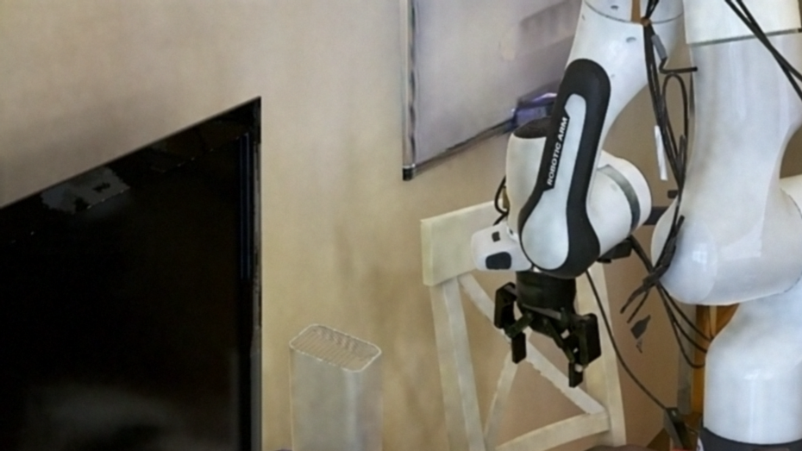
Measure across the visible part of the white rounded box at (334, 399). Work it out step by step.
Real span ~ 12.7 cm
Opposite edges: (290, 401), (382, 398)
Apparent span = sqrt((382 - 290)**2 + (401 - 398)**2) = 92 px
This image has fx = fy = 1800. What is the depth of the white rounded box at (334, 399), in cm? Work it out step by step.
Depth = focal length * real span / apparent span = 1800 * 12.7 / 92 = 248.5 cm
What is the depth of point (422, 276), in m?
2.92
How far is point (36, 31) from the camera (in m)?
1.92
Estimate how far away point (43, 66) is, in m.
1.93
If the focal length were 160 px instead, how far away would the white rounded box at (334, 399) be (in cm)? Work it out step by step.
Depth = focal length * real span / apparent span = 160 * 12.7 / 92 = 22.1 cm
